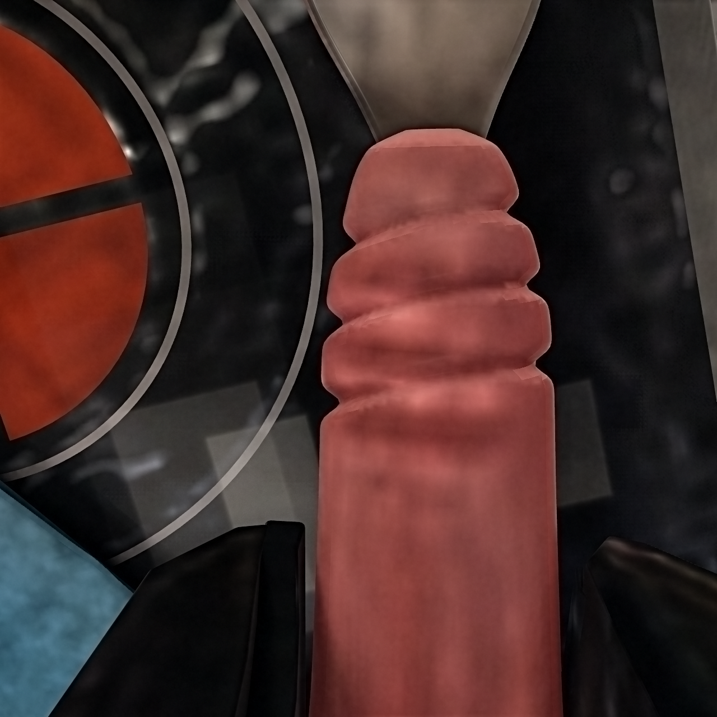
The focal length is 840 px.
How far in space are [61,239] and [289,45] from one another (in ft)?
0.111

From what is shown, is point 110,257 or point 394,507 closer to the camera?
point 394,507

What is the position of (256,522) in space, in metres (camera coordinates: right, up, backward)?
(-0.013, -0.020, -0.104)

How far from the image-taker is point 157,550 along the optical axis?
10.5cm

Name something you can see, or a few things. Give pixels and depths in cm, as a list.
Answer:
- fork [424,328]: 6.0 cm

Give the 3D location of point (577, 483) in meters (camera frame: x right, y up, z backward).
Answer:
(0.027, -0.015, -0.103)

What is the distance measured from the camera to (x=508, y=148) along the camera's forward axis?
93mm

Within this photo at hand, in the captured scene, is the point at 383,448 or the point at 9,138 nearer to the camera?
the point at 383,448

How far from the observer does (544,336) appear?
0.062m

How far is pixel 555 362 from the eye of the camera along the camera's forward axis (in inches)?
3.90

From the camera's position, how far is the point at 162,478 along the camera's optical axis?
0.103m

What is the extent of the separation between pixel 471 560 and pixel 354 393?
15 mm

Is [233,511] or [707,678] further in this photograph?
[233,511]

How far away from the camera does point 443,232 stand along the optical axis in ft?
0.197

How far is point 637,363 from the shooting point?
0.099m

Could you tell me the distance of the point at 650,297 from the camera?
9.7cm

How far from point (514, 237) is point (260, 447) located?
1.99 inches
